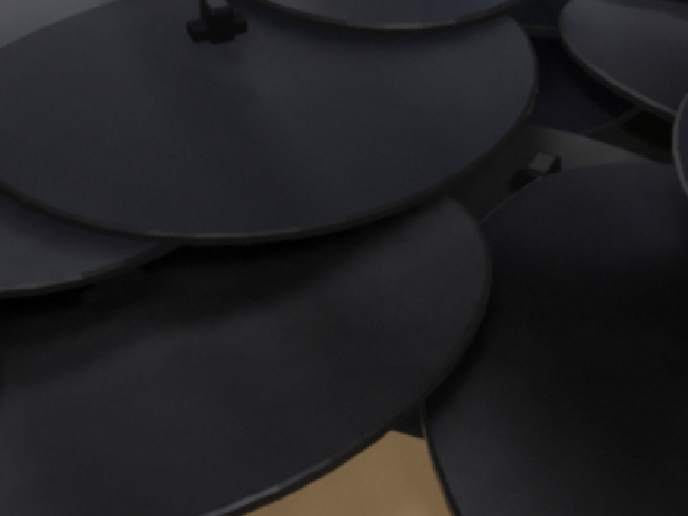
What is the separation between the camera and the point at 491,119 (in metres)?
0.21

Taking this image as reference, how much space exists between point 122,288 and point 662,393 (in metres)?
0.06

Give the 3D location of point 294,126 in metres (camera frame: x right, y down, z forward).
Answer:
(-0.006, -0.016, 0.210)

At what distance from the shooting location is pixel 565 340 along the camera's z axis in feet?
0.60

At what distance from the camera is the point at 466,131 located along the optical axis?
0.21 m

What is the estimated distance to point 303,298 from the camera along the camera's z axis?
19.1cm

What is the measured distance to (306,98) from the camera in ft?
0.70

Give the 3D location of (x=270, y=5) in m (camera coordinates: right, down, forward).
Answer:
(-0.009, -0.032, 0.225)

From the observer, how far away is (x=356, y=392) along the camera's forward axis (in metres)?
0.17

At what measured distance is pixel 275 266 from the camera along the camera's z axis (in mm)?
197

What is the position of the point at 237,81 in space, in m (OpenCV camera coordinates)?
(-0.013, -0.022, 0.217)

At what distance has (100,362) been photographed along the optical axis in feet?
0.62

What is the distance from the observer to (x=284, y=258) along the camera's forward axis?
19.8 centimetres
